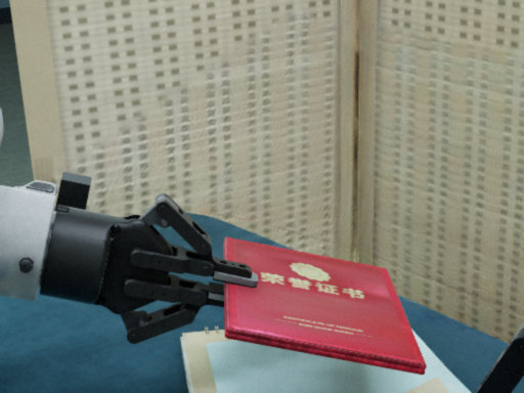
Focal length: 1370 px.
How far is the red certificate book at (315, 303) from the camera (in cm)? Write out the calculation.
Real size ~ 15.7 cm
Edges: (224, 287), (408, 321)
Apparent size = sqrt((408 - 224)**2 + (321 - 287)**2) = 187 px
Distance from the camera = focal length * real size / apparent size = 1370 * 15.7 / 187 = 115.0 cm
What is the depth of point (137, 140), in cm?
171.6
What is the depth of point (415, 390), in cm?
117.6
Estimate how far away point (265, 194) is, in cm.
184.3
